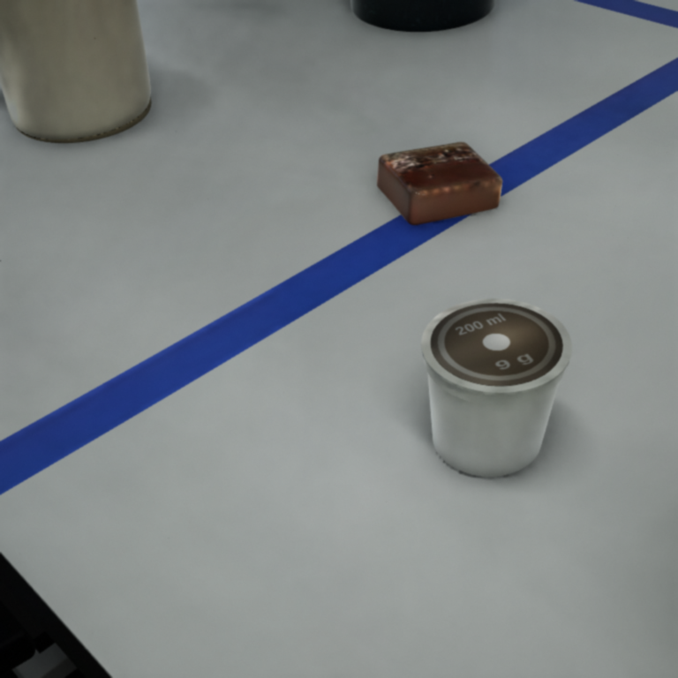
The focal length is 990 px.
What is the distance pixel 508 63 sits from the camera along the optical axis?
57.6 cm

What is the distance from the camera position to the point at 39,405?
0.361 meters

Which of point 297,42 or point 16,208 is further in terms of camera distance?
point 297,42

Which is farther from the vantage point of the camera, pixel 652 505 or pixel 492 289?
pixel 492 289

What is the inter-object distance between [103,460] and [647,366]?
0.648ft

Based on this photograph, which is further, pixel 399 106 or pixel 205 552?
pixel 399 106

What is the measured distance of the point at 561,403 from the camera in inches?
13.71

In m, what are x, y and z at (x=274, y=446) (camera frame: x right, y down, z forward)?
(-0.022, 0.037, 0.339)

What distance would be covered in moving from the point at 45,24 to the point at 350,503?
0.303 metres

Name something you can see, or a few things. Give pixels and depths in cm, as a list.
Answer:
- coffee pod [492, 417]: 29.7 cm
- small brown packet [459, 192]: 43.9 cm

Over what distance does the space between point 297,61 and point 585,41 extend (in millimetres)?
174

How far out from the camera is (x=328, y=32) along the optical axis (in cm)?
62.7

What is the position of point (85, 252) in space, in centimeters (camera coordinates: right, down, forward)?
(-11.3, -3.8, 44.0)

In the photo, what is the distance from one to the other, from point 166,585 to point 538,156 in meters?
0.294

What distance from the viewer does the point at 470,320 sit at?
1.028ft

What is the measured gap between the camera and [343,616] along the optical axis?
283mm

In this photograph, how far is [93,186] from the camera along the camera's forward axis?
48.7 centimetres

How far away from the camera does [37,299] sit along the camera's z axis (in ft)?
1.357
